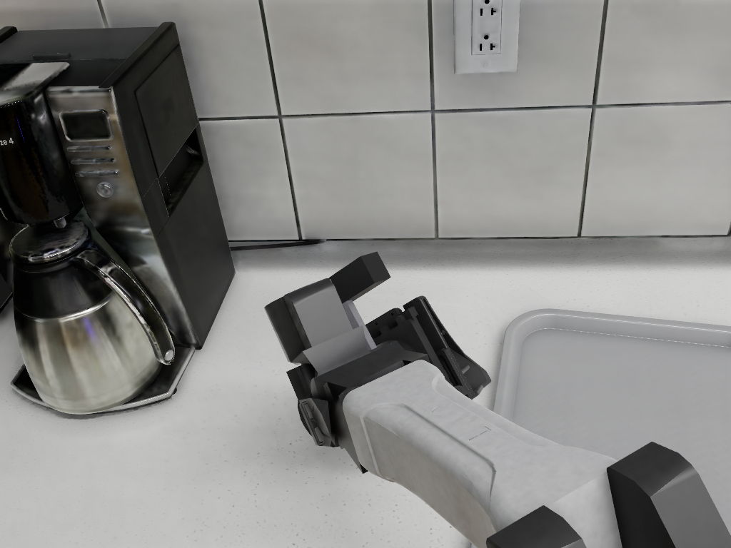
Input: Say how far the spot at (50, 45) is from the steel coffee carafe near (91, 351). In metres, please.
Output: 0.339
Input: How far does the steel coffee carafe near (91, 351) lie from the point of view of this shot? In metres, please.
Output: 0.795
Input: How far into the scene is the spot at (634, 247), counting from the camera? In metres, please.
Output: 1.025
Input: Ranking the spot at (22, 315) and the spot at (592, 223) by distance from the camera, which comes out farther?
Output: spot at (592, 223)
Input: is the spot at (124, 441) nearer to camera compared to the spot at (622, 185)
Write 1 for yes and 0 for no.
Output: 1
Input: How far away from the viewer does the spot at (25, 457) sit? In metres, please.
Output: 0.814
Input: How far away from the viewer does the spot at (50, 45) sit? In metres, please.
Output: 0.811
